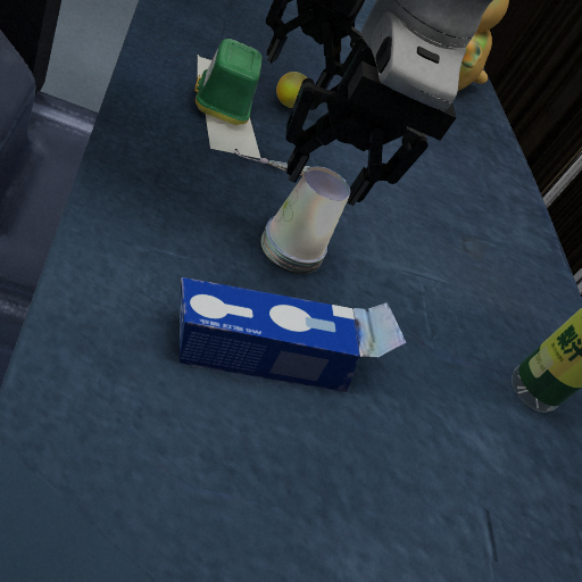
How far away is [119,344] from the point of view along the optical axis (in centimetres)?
63.2

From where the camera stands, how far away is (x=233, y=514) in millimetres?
571

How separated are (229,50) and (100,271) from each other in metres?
0.37

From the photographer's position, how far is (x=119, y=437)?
1.882 ft

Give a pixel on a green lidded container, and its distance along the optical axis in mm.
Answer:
(224,81), 881 mm

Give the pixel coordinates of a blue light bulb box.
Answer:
(248,327)

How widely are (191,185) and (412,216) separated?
0.32 m

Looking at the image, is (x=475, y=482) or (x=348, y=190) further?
(x=348, y=190)

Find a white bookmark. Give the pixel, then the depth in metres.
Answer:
[221, 131], 0.909 metres

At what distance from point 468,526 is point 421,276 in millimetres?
327

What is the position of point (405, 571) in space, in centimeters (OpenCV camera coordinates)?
(9.7, 23.8, 60.2)

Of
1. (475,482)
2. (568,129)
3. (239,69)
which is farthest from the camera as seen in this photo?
(568,129)

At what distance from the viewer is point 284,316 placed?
66.8 centimetres

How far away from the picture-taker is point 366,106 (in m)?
0.60

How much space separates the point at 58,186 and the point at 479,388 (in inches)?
31.90

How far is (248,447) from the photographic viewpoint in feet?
2.03

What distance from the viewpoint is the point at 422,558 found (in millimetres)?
617

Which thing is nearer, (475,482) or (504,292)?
(475,482)

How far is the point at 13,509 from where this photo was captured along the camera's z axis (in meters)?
0.50

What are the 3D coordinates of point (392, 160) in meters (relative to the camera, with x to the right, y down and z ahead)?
(0.105, -0.135, 0.735)
